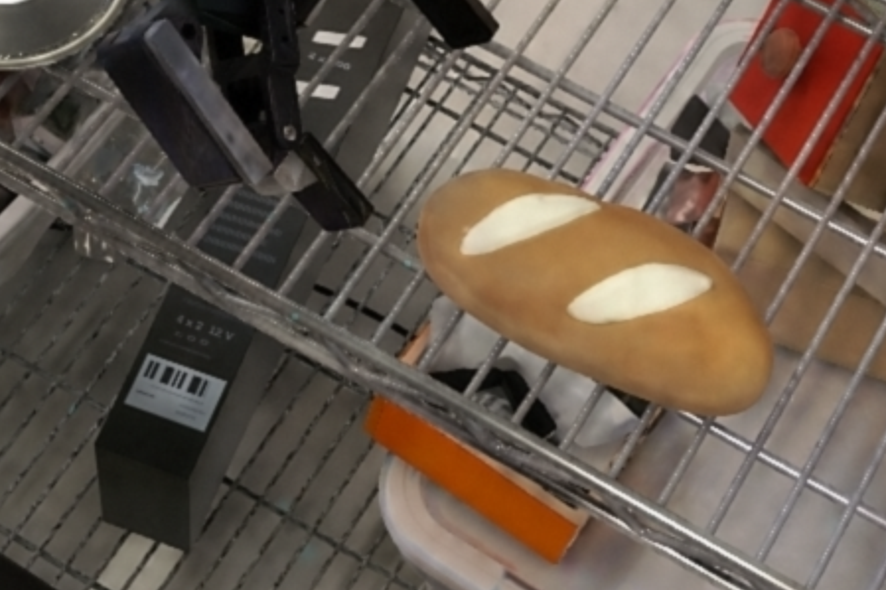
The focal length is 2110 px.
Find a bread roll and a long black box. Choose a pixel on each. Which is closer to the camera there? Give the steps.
Bread roll: pixel (583, 308), depth ≈ 73.9 cm
Long black box: pixel (147, 492), depth ≈ 128.9 cm
Compare the depths: 73.9 < 128.9
Closer: bread roll
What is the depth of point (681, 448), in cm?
123.4
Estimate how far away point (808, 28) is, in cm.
109.8
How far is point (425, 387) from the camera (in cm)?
76.8
